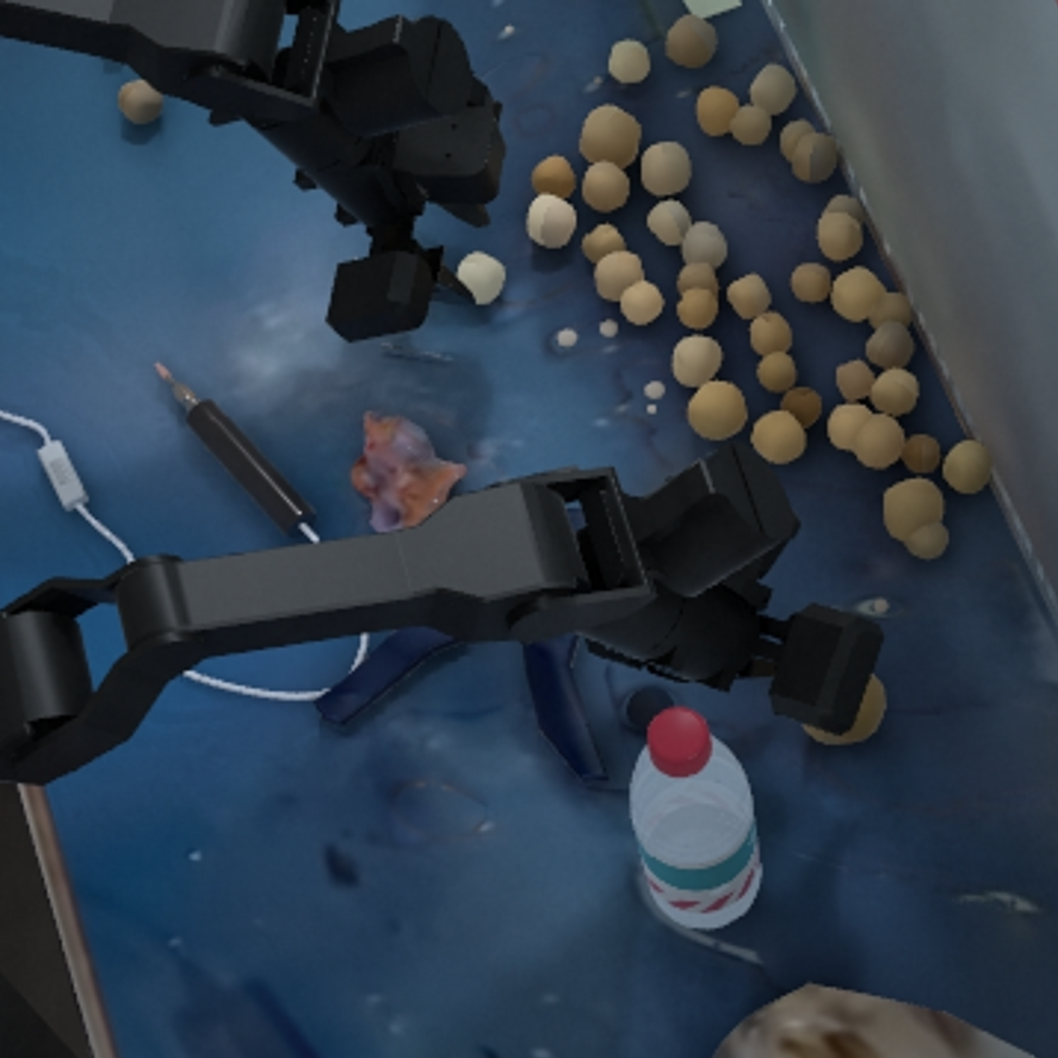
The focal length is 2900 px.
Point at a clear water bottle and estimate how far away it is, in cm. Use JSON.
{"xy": [710, 852], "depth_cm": 150.9}
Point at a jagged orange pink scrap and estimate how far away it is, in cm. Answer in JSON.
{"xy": [400, 459], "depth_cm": 176.9}
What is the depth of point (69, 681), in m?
1.428
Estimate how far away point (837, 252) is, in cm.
178.4
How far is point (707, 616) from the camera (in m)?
1.518
